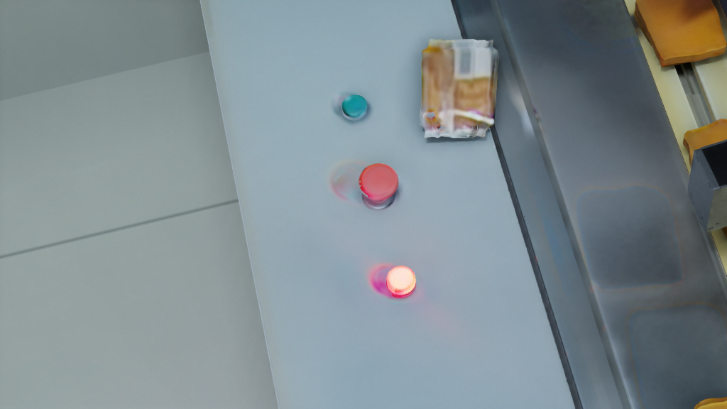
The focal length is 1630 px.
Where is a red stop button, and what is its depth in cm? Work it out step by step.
Pixel: (379, 184)
Endpoints: (358, 181), (398, 181)
Size in pixels = 398 - 358 = 40 px
Physical size ≈ 3.8 cm
Distance from the camera = focal length * physical size / size in pixels = 1630 * 3.8 / 40 = 154.8 cm
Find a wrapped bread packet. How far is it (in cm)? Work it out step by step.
Pixel: (462, 94)
Endpoints: (421, 87), (496, 89)
Size in pixels = sqrt((496 - 421)^2 + (89 - 87)^2) = 75 px
Physical size ≈ 7.4 cm
Distance from the camera = focal length * physical size / size in pixels = 1630 * 7.4 / 75 = 160.8 cm
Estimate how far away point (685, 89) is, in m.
1.631
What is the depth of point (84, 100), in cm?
260.3
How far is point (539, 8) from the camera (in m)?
1.625
